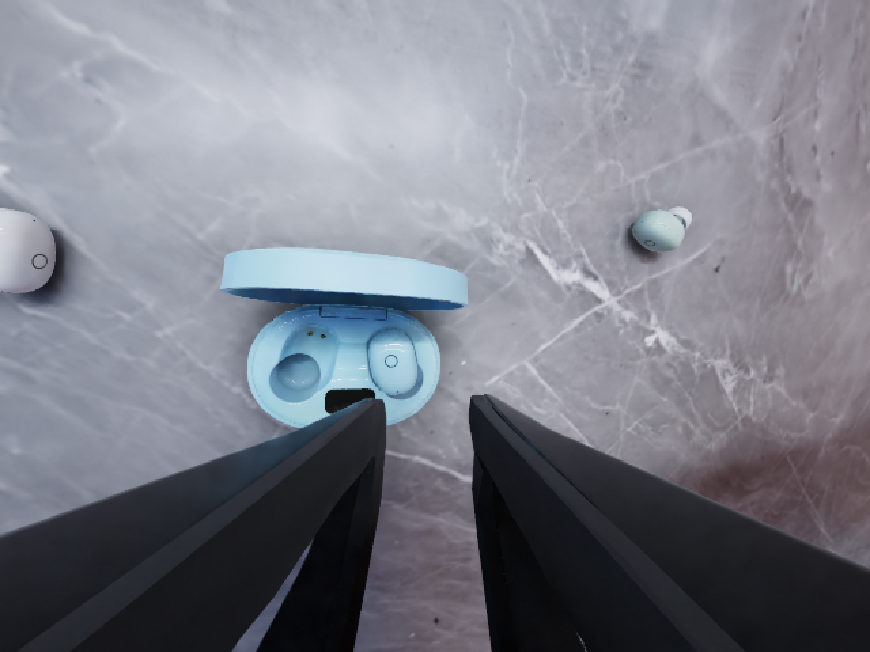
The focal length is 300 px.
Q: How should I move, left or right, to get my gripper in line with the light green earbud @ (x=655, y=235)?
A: Right.
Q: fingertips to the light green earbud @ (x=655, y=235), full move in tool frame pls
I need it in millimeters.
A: Right 96 millimeters, up 44 millimeters, forward 69 millimeters.
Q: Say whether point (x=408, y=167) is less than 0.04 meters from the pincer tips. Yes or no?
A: No.
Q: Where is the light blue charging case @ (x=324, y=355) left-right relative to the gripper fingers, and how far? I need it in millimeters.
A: Left 34 millimeters.
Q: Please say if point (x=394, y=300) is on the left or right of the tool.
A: Left.
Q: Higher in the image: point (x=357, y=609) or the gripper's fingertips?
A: The gripper's fingertips.
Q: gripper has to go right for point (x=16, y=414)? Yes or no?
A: No.
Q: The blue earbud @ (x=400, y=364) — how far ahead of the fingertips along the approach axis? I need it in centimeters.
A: About 2.1 centimeters.
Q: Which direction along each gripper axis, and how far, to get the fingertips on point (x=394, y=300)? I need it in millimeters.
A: Left 11 millimeters, up 24 millimeters, forward 33 millimeters.
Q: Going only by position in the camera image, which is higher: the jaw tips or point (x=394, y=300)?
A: Point (x=394, y=300).
